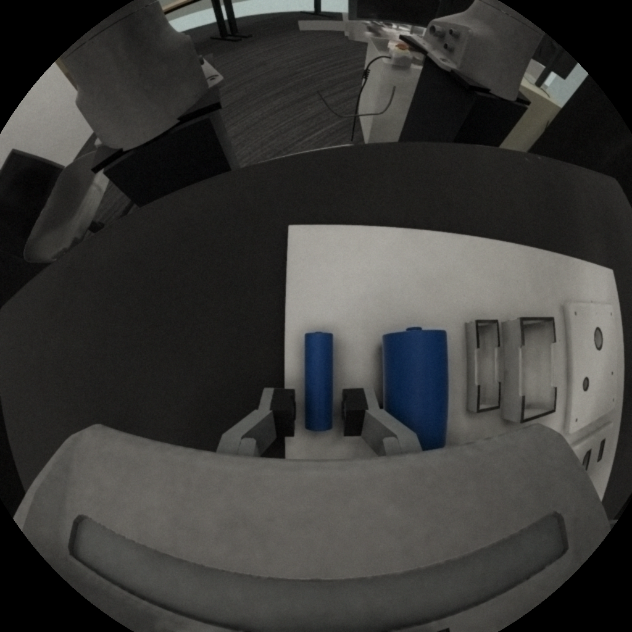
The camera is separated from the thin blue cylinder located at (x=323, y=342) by 12.3 cm.
